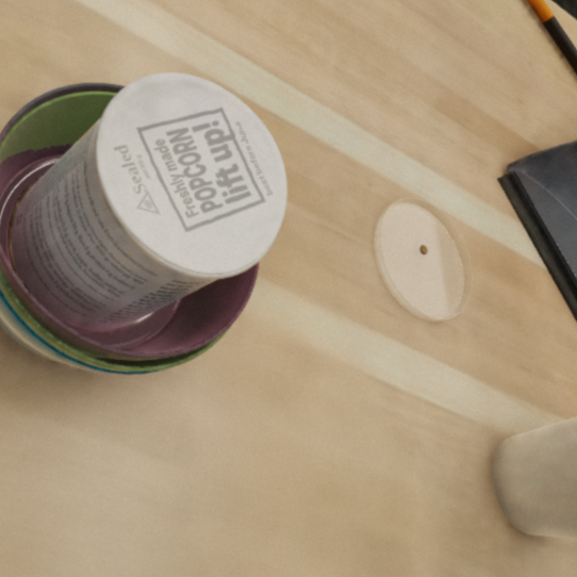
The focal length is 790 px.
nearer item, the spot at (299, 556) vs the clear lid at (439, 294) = The spot at (299, 556)
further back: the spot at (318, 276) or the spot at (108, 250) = The spot at (318, 276)
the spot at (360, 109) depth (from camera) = 505 millimeters
